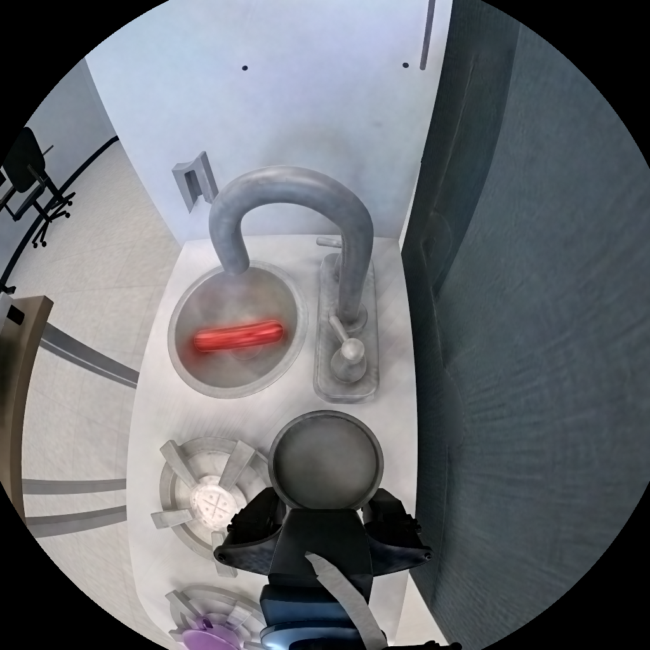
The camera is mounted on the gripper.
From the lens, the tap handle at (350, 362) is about 17.2 cm away.
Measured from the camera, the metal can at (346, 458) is 12.9 cm away.
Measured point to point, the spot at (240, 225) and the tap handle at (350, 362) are 11.5 cm apart.
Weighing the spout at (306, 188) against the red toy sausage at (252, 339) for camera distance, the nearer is the spout.
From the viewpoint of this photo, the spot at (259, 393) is 21.6 cm away.
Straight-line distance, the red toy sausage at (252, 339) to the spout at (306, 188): 18.8 cm.
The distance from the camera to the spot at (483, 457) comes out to 16.1 cm.
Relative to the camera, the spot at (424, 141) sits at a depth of 17.0 cm.
